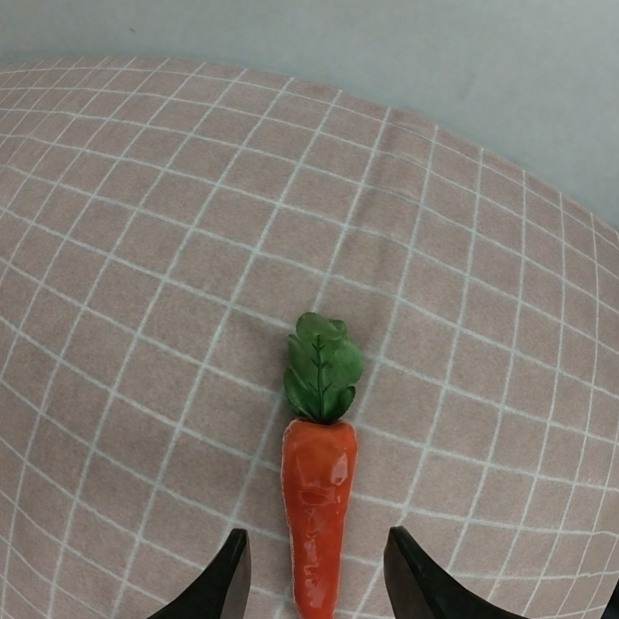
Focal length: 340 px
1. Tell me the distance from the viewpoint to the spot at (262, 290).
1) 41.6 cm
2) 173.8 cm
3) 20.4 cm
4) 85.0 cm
3
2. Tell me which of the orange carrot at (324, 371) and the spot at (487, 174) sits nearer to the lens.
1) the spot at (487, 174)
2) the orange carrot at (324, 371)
2
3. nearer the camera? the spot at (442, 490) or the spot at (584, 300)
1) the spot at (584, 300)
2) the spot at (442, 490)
2
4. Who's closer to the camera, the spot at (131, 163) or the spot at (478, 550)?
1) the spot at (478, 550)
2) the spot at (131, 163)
1
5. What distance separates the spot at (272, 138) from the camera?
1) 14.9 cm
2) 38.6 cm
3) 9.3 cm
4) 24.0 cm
4
